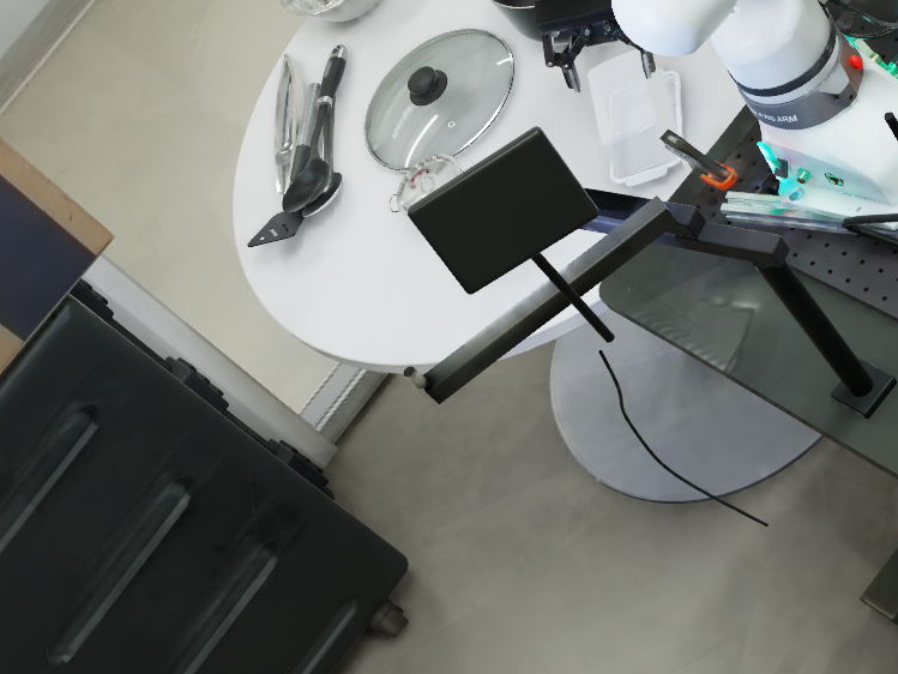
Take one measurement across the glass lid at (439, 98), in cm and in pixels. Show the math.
Real span ~ 24.6 cm
Opposite edges: (377, 161), (501, 38)
Apparent span = sqrt((501 - 377)**2 + (161 - 38)**2) = 175 px
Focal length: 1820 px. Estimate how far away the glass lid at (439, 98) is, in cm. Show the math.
Distance = focal length * real span / apparent span = 1820 * 24.6 / 175 = 255.8 cm
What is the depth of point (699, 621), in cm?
276.9
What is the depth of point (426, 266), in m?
2.423
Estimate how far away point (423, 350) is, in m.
2.343
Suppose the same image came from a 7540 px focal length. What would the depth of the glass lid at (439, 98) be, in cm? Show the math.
Distance = focal length * real span / apparent span = 7540 * 24.6 / 175 = 1059.9 cm
